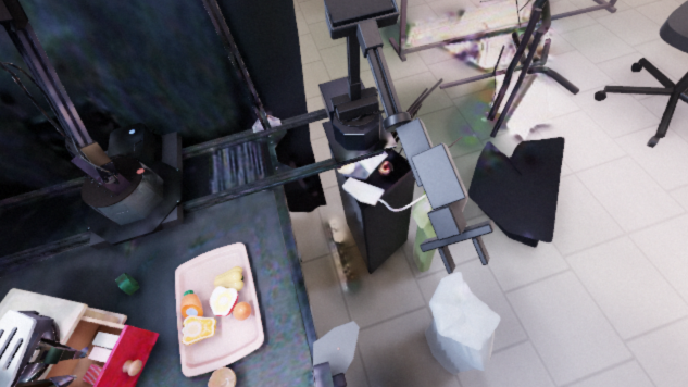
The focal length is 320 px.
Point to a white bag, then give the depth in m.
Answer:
(450, 340), 0.849 m

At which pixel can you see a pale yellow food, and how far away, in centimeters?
[236, 279], 64.1 centimeters

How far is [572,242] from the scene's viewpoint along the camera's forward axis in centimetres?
138.0

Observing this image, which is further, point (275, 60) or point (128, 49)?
point (275, 60)

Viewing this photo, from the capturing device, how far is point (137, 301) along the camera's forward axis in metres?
0.670

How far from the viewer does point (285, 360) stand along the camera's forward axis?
582 millimetres

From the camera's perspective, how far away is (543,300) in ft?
4.189

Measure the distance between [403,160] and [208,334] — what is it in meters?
0.678

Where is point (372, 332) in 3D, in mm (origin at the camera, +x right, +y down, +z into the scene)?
(116, 545, 1294)

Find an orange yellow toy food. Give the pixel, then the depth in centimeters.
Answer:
(198, 331), 60.2 centimeters

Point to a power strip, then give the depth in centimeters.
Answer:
(371, 194), 90.8 centimeters

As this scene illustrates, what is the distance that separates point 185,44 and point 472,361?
0.983 meters

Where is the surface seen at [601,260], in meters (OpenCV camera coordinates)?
(1.084, 0.279, 1.329)

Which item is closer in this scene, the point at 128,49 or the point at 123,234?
the point at 128,49

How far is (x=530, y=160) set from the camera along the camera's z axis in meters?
1.418

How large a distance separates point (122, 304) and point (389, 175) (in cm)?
70.5

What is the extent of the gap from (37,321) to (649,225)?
77.47 inches

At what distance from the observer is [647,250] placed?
132.7 cm

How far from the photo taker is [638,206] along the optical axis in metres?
1.430

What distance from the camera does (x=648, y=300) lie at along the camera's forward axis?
1231 millimetres
